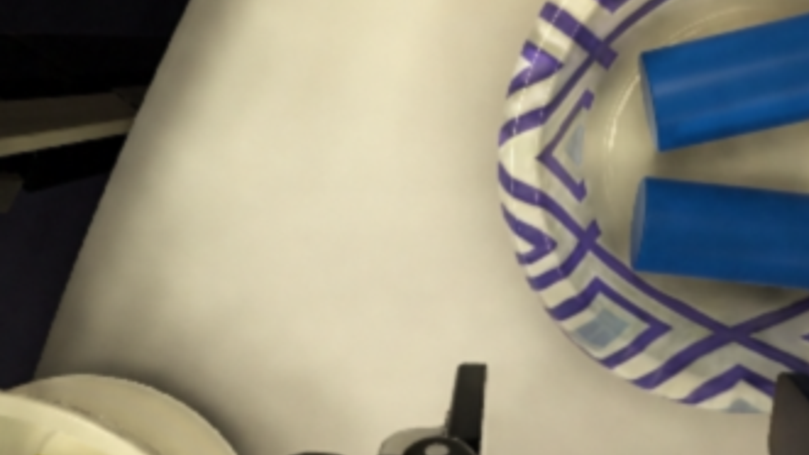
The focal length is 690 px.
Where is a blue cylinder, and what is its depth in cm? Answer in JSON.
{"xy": [724, 248], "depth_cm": 19.8}
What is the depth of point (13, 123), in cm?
20.1
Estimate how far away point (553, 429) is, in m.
0.255
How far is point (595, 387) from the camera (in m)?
0.249
